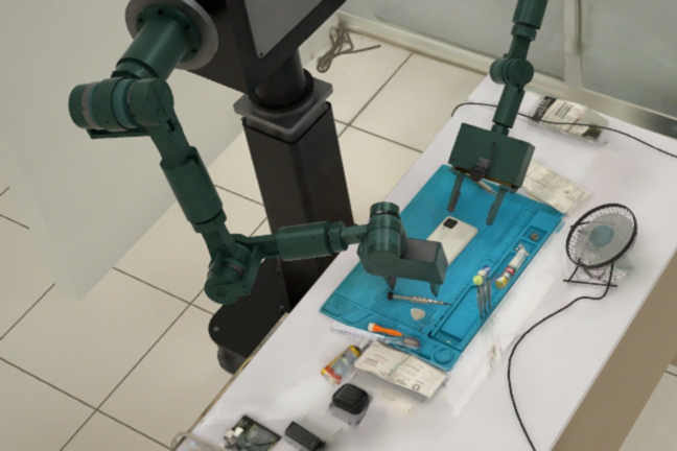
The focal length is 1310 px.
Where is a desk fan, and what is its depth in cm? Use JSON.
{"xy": [609, 243], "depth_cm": 254.8}
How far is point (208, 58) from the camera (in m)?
2.259
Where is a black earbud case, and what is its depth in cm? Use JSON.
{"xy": [347, 400], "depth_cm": 242.1}
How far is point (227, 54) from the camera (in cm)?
234.6
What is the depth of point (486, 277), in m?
2.450
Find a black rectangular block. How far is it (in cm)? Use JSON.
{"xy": [306, 435], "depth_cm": 239.1}
